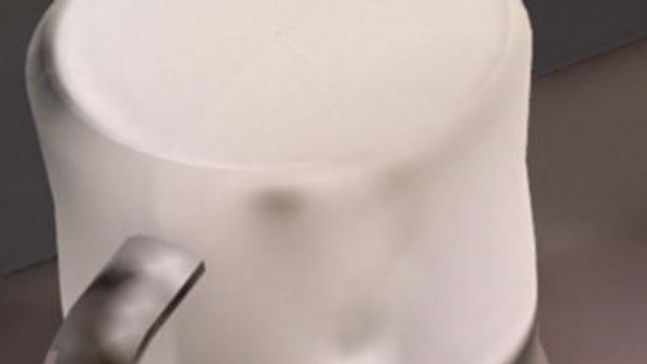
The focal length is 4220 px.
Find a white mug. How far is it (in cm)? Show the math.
Pixel: (320, 211)
Edge pixels: (61, 294), (537, 288)
Span in pixels = √((537 - 61)² + (294 - 288)²) = 476 px
True span ≈ 7.0 cm
Distance = focal length × true span / span in pixels = 4220 × 7.0 / 476 = 62.1 cm
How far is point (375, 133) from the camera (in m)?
0.59
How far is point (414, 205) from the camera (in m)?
0.59
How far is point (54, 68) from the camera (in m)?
0.60
